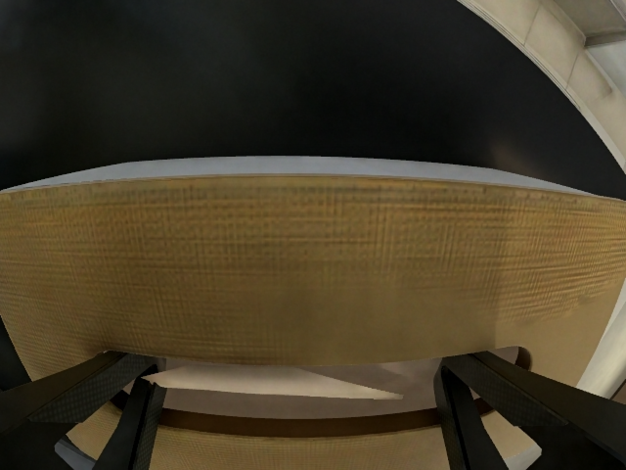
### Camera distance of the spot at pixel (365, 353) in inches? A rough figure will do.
3

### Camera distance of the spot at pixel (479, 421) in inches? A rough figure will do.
3

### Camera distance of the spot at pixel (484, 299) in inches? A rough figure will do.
3

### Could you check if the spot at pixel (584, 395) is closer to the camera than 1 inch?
no

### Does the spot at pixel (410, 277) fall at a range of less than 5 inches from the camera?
yes

